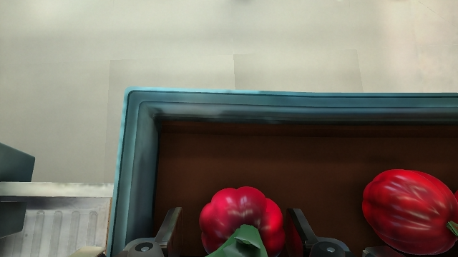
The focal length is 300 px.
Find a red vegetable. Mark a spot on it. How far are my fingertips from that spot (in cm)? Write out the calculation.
Where the fingertips would meet: pixel (233, 225), depth ≈ 16.3 cm
Red vegetable: pixel (245, 222), depth ≈ 14.1 cm
Forward = object depth - fingertip depth = 14.1 - 16.3 = -2.2 cm
Right of the fingertips ≈ 0.5 cm
Down from the fingertips ≈ -0.9 cm
Straight-line distance = √(forward² + right² + down²) = √((-2.2)² + 0.5² + (-0.9)²) = 2.4 cm
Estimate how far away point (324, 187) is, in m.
0.184
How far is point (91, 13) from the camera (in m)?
1.017
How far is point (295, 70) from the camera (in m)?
0.961
